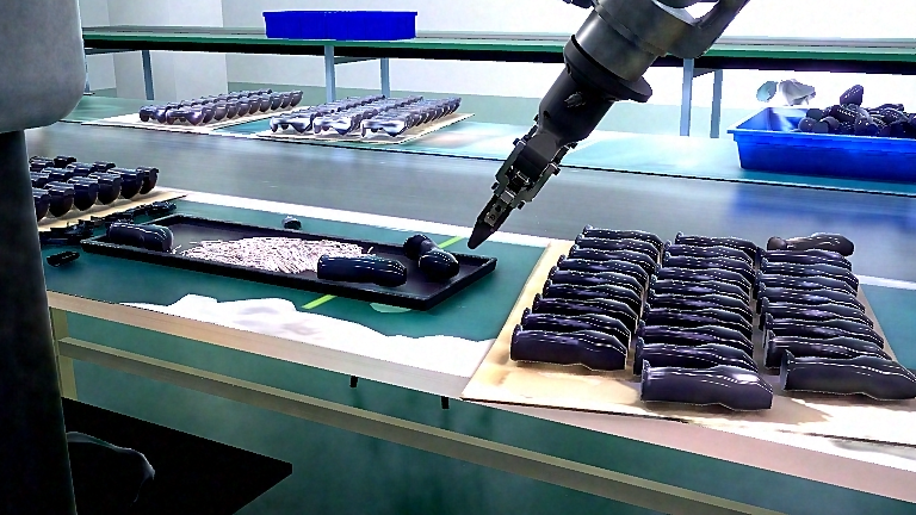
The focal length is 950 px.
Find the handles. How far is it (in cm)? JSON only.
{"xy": [390, 119], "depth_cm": 184.6}
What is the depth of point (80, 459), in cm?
122.8
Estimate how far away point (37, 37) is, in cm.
63.7
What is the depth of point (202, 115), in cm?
202.0
